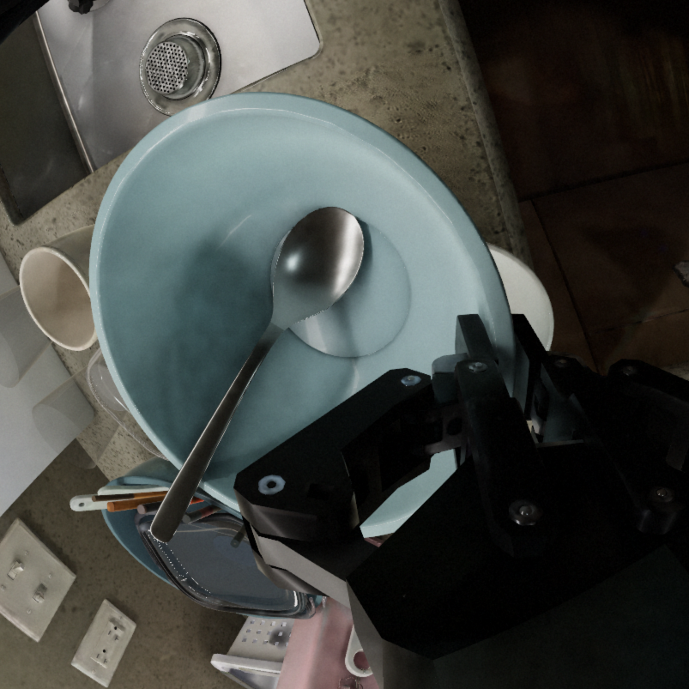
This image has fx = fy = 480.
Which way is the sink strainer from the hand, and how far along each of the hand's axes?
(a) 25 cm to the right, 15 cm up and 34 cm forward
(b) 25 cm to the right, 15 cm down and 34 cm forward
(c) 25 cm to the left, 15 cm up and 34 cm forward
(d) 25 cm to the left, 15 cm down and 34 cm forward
c
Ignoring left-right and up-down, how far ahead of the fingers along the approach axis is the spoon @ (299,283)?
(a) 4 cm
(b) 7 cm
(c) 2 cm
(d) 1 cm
b
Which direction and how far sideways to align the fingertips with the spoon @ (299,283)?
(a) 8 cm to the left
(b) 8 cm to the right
a
